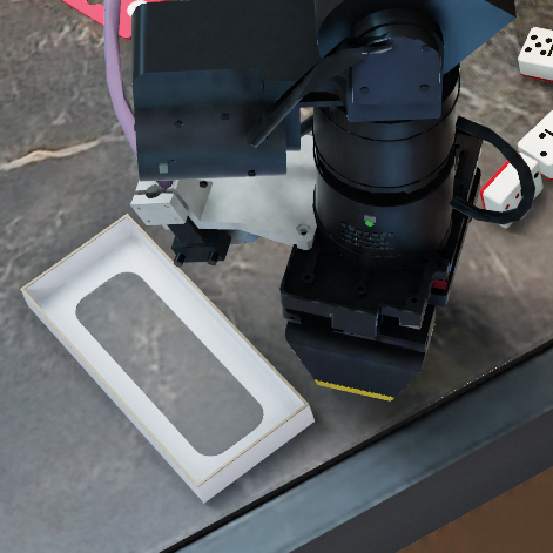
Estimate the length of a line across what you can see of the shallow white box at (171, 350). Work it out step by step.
Physical span ≈ 6.5 cm
Opposite edges: (114, 402), (218, 309)
Span in pixels = √((218 - 114)² + (402 - 309)²) = 140 px
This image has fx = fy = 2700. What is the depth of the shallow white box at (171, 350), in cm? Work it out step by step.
Depth = focal length × physical span / span in pixels = 2700 × 6.5 / 140 = 125.4 cm
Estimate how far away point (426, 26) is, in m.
0.972
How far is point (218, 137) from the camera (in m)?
1.040
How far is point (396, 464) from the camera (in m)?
1.194
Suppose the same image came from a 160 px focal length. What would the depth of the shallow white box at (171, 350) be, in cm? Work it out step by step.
Depth = focal length × physical span / span in pixels = 160 × 6.5 / 140 = 7.4 cm
